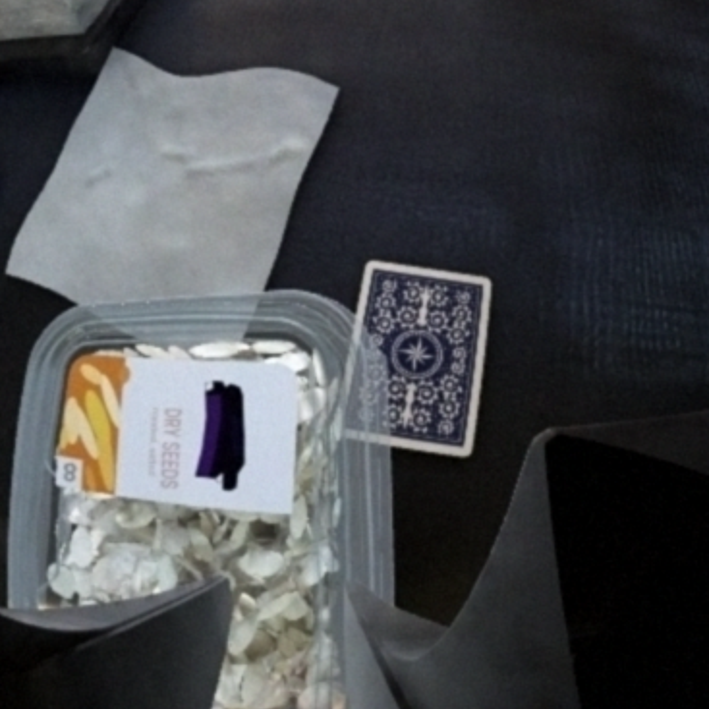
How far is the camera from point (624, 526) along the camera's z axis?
22mm

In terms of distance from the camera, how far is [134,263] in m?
0.27

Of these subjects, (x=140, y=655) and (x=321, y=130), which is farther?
(x=321, y=130)

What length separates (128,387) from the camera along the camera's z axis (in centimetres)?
18.4

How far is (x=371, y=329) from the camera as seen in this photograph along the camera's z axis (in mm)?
257

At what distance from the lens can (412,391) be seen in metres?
0.25

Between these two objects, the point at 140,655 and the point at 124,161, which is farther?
the point at 124,161

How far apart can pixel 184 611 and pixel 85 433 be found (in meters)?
0.12

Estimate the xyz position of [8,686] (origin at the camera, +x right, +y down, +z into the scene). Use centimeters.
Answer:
(-2.8, 2.9, 3.4)

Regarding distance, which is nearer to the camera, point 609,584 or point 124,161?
point 609,584

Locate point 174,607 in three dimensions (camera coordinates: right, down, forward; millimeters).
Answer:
(-28, 41, 77)

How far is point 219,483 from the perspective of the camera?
174 mm

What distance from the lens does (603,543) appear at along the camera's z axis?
0.075 ft

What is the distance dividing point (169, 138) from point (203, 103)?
0.03m

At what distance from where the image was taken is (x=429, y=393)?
0.25 metres

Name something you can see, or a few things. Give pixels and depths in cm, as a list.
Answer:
- white napkin (174,161): 29.2 cm

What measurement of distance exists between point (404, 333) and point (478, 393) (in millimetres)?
45

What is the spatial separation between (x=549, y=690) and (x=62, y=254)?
1.056 feet
